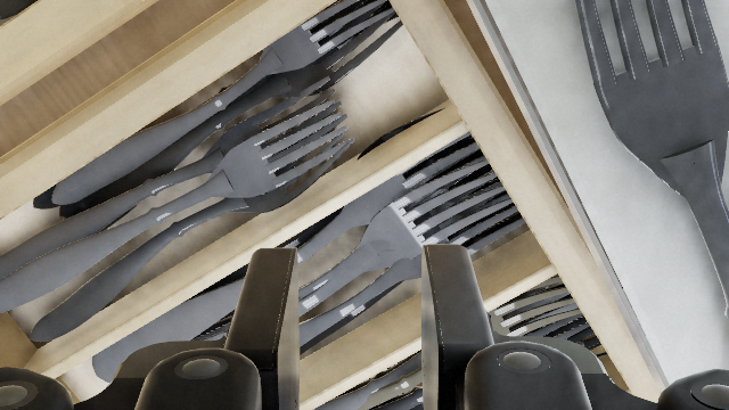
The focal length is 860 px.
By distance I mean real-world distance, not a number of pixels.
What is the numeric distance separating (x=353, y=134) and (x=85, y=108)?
0.360 feet

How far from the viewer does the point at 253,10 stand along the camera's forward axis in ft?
0.96

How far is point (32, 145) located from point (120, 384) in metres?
0.24

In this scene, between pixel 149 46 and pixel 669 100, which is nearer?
pixel 669 100

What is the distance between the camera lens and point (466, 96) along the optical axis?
302 millimetres

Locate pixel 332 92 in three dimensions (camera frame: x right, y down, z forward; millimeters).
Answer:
(-13, -44, 338)

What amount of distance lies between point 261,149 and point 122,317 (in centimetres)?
9.0

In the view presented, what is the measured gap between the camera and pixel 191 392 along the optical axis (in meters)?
0.08

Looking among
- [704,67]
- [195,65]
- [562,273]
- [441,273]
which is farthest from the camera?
[562,273]

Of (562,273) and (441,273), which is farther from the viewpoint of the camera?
(562,273)

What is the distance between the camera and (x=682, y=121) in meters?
0.16

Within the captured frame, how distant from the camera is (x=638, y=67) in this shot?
0.15 m

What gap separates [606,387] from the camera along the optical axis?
0.10 metres

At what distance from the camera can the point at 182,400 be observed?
0.08 metres

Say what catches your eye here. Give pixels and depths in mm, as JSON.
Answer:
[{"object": "metal fork", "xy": [687, 100], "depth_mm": 155}]

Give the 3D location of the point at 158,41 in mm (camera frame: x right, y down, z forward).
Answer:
(-87, -69, 364)

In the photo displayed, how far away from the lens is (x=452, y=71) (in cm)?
29.9

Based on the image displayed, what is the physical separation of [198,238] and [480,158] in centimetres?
12.7
